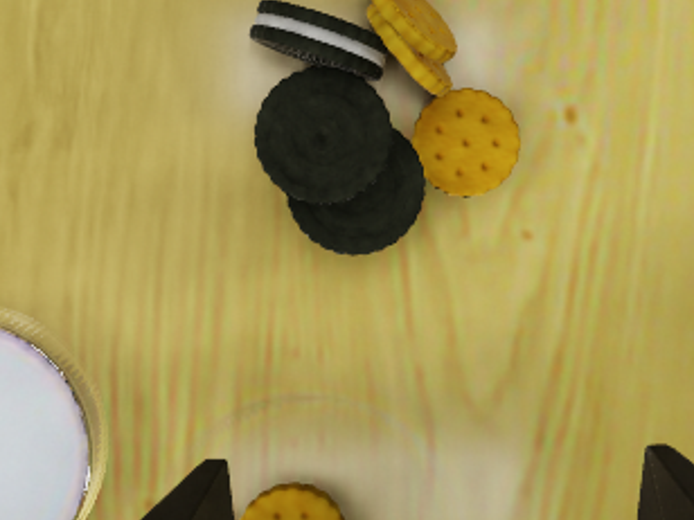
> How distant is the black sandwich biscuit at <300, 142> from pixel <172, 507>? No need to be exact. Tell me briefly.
About 15 cm apart.
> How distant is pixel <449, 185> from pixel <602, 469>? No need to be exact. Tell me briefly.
About 11 cm apart.
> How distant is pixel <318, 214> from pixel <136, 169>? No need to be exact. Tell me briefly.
About 6 cm apart.
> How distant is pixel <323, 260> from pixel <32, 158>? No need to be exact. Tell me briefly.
About 9 cm apart.
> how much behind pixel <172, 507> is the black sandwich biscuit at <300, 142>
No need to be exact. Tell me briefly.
Roughly 14 cm.
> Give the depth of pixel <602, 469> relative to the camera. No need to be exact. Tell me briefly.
It's 28 cm away.
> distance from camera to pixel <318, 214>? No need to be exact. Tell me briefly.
About 25 cm.
